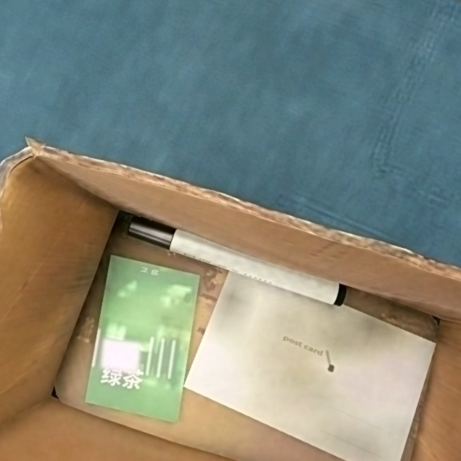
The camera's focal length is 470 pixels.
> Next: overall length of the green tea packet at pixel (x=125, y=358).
9.1 cm.
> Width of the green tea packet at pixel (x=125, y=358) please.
6.0 cm.
